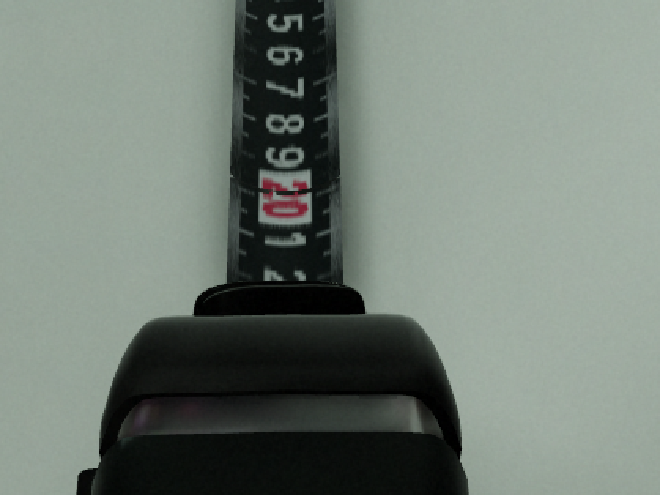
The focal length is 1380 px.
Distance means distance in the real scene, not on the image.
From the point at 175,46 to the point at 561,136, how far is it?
88mm

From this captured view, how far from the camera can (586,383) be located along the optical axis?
0.26 m

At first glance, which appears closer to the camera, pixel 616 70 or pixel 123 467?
pixel 123 467

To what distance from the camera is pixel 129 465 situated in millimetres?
148

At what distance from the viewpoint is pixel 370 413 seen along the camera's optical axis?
0.15m

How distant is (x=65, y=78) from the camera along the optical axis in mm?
303

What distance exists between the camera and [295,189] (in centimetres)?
27.3

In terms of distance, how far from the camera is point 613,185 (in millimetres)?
285

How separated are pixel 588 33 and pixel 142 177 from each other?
10.7 centimetres

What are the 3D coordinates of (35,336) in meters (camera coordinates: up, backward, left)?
(-0.017, -0.261, 0.056)

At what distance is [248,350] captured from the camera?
0.16 meters

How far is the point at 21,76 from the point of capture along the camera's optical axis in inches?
11.95

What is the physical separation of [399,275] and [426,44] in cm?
6.5

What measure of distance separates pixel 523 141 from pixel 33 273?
10.6 centimetres

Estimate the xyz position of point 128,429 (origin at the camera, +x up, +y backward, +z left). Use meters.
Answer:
(-0.021, -0.155, 0.023)

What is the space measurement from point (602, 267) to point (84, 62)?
0.12 meters

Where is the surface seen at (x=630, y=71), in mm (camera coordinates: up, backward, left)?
(39, -306, -66)

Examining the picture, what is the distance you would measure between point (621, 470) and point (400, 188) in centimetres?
7.5

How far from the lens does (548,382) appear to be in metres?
0.26
